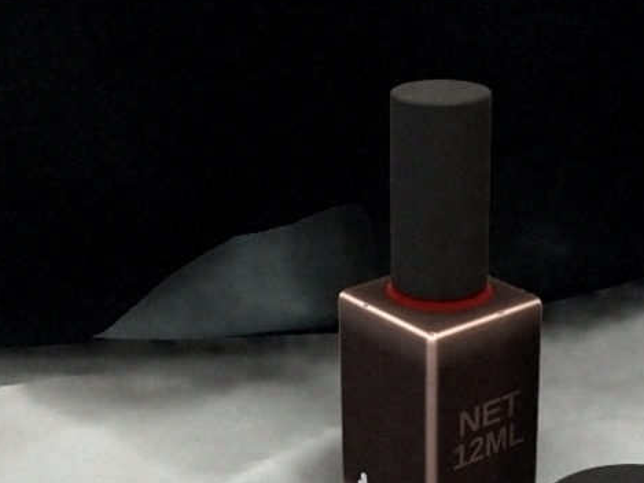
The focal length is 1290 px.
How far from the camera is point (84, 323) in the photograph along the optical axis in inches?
11.66

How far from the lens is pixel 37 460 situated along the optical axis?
266 millimetres

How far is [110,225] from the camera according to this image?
0.910ft

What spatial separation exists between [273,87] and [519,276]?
0.079 metres

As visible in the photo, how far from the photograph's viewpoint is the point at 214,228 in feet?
0.925

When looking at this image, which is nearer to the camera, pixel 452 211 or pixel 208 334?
pixel 452 211

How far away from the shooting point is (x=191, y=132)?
10.50 inches

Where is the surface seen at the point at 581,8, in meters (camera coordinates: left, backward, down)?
(-0.051, -0.255, -0.046)

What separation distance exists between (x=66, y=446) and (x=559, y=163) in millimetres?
123

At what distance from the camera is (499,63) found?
10.54 inches

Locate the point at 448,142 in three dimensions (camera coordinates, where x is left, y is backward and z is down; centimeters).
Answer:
(-2.0, -20.8, -1.6)

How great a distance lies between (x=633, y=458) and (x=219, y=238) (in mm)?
100

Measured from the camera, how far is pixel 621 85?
27.4cm

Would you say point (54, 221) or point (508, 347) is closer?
point (508, 347)

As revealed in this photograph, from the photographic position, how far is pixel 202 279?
290 mm

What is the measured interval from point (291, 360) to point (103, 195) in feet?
0.221

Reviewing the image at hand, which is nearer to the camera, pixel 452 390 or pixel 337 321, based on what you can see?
pixel 452 390
